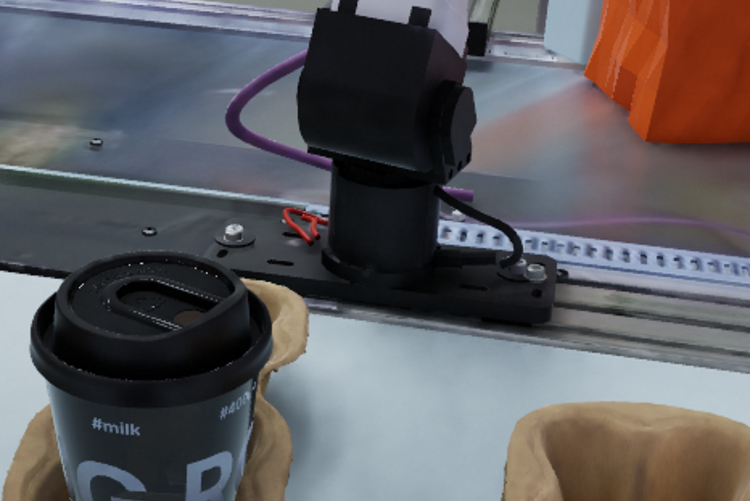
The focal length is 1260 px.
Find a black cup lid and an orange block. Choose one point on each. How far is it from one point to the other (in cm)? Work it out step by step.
Black cup lid: at (86, 337), depth ≈ 44.2 cm
Orange block: at (712, 31), depth ≈ 91.9 cm
Gap in the image plane ≈ 40.2 cm
Depth gap = 91.9 − 44.2 = 47.7 cm
Total distance = √(gap in the image plane² + depth gap²) = √(40.2² + 47.7²) = 62.4 cm
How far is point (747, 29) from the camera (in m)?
0.92
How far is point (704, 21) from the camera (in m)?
0.92
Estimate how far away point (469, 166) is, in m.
0.90
